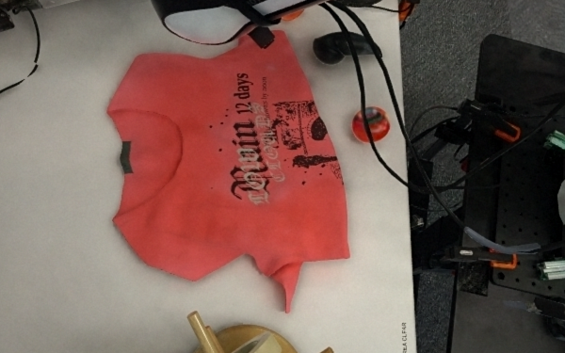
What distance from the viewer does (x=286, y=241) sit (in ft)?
2.432

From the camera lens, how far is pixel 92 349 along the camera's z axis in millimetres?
719

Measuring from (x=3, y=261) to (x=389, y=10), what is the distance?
0.716m

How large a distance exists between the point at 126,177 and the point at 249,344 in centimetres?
30.7

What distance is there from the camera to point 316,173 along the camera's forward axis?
78.5 cm

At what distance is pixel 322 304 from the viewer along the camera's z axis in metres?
0.752

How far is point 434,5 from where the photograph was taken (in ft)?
5.947

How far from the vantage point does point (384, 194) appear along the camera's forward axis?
31.77 inches

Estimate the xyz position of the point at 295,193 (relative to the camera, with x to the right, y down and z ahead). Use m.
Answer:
(0.021, 0.024, 0.773)

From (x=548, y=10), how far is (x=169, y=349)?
5.973ft

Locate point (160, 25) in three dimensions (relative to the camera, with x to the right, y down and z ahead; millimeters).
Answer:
(-203, -254, 873)

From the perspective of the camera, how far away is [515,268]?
757 mm

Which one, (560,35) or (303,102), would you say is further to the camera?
(560,35)

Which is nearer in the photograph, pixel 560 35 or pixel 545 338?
pixel 545 338

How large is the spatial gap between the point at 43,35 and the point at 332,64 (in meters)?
0.468

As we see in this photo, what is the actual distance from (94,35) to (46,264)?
0.366m

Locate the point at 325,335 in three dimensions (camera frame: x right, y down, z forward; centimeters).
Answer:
(6.2, 22.0, 73.9)

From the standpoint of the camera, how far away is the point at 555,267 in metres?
0.743

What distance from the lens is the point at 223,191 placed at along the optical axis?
777mm

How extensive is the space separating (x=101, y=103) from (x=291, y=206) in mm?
338
